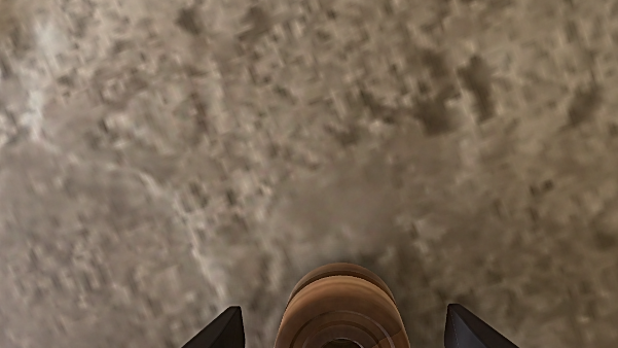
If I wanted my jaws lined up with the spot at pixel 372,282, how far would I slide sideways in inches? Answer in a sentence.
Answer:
The horizontal offset in the image from the tool tip to the spot at pixel 372,282 is 0.3 inches right.
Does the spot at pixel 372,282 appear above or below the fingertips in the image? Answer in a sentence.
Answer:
The spot at pixel 372,282 appears above the fingertips in the image.
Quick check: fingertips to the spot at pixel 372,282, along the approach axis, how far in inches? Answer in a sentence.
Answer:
The forward offset of the spot at pixel 372,282 from the gripper's fingertips along the gripper's pointing direction is 0.2 inches.
